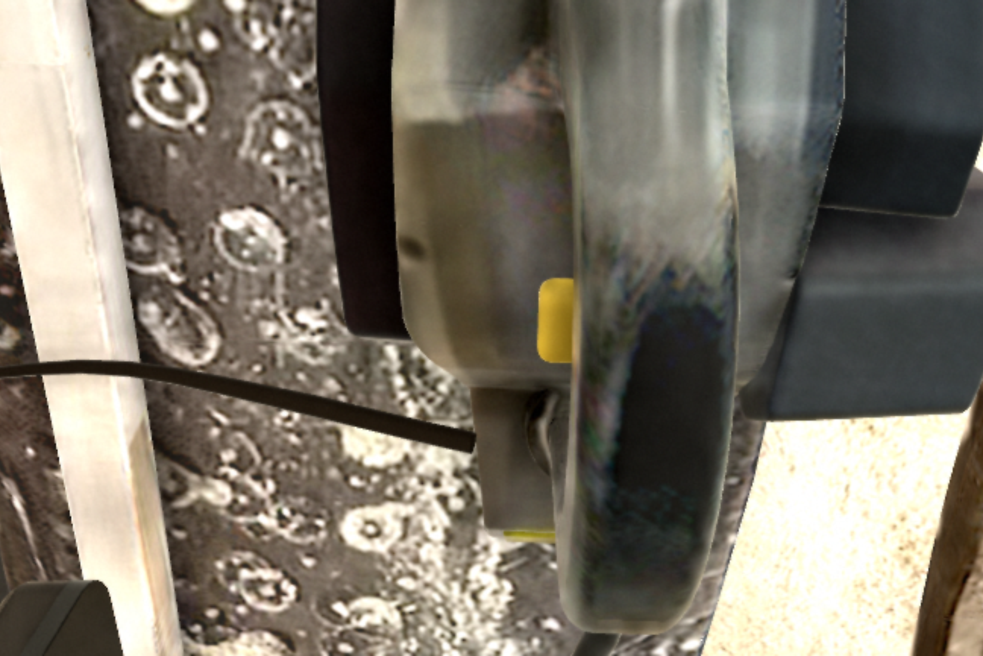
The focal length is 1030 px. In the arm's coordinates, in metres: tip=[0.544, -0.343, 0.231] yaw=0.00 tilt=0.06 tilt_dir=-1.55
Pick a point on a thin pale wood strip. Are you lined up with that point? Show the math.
Thin pale wood strip: pixel (21, 50)
Where the gripper would land: (565, 138)
Error right in the image ≈ -0.151 m
Error up in the image ≈ 0.004 m
Image right, in the arm's axes = (cos(yaw), sin(yaw)) = (cos(0.00), sin(0.00)) = (1.000, 0.000)
Image up, in the arm's axes = (-sin(yaw), cos(yaw)) = (0.000, 1.000)
Move = error right * image right + error up * image up = -0.151 * (1.000, 0.000) + 0.004 * (0.000, 1.000) = (-0.151, 0.004) m
Goal = tip + move = (0.544, -0.343) + (-0.151, 0.004) = (0.393, -0.339) m
Distance to move = sqrt((-0.151)^2 + 0.004^2) = 0.151 m
Lined up (within 0.02 m)? 0.151 >= 0.02, so no
